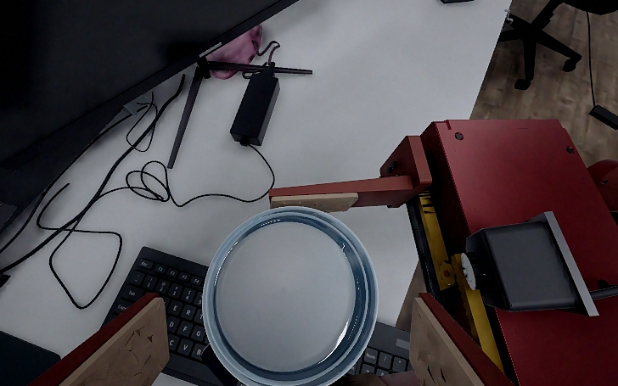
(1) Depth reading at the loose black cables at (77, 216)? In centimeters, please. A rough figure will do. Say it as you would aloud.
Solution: Forty-two centimetres.
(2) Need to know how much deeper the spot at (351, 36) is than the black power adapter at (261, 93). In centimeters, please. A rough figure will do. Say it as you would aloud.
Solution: Ten centimetres.
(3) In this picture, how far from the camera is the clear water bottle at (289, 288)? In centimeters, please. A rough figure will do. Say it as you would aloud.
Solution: Eight centimetres.
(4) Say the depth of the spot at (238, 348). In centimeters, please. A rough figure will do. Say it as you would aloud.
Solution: Seven centimetres.
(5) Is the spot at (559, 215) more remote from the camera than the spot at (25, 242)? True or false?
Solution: False.
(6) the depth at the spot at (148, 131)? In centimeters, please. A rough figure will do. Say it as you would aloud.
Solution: Forty-six centimetres.
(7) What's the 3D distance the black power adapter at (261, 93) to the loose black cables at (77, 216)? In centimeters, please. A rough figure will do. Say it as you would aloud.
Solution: Thirty-six centimetres.
